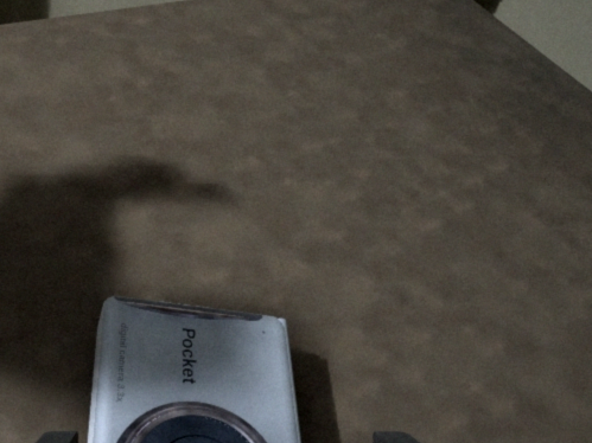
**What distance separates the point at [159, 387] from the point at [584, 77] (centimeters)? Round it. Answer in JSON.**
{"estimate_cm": 48}

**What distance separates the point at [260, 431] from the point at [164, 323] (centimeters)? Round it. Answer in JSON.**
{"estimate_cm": 5}

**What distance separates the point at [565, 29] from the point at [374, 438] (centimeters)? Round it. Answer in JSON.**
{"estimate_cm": 50}

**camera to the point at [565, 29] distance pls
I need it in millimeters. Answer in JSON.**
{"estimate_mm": 591}

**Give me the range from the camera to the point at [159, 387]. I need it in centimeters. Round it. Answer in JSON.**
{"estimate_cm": 21}

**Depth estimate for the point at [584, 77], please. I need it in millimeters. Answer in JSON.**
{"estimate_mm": 589}

